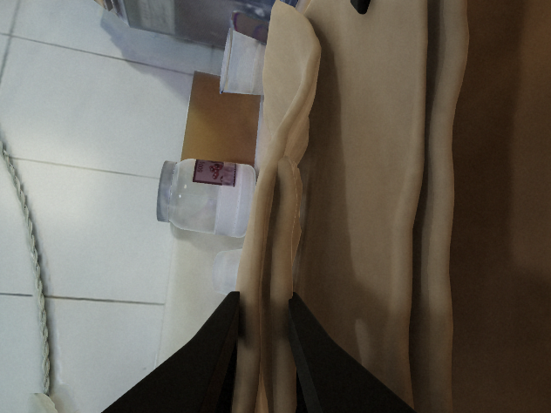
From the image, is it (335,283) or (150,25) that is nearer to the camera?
(335,283)

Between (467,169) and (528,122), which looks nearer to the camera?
(528,122)

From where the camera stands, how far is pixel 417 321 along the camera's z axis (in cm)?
10.3

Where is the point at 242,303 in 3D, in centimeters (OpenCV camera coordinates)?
(-0.9, 2.8, 10.5)

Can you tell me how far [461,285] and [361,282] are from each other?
0.239 ft

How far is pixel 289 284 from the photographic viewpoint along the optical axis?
0.11 meters

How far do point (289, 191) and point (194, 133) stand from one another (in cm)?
68.7

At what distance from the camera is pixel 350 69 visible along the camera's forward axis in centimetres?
16.3

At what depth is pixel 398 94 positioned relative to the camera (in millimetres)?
115

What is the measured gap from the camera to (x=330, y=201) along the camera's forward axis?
180 mm

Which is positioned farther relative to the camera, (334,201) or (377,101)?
(334,201)

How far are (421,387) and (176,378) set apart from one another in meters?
0.07

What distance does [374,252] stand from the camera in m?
0.11

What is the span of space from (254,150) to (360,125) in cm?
67.0

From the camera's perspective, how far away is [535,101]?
0.461 feet

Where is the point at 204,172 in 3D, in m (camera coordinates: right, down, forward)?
(-0.125, -0.059, 0.635)

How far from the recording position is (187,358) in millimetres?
70
